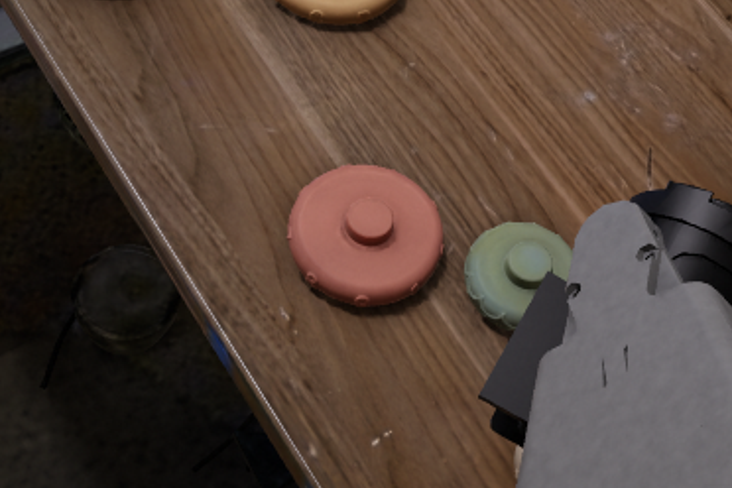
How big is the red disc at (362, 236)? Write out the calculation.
Actual size ≈ 8.4 cm
Endpoints: (287, 236), (442, 236)
Size in the image = 442 − 287 = 155 px
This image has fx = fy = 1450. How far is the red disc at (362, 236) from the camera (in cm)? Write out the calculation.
Distance from the camera = focal length × actual size / size in the image = 1450 × 8.4 / 155 = 78.6 cm
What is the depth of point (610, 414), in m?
0.444
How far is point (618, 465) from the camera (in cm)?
42.7
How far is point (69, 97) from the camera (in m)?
0.821
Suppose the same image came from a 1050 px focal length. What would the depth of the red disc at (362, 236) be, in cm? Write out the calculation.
Distance from the camera = focal length × actual size / size in the image = 1050 × 8.4 / 155 = 56.9 cm
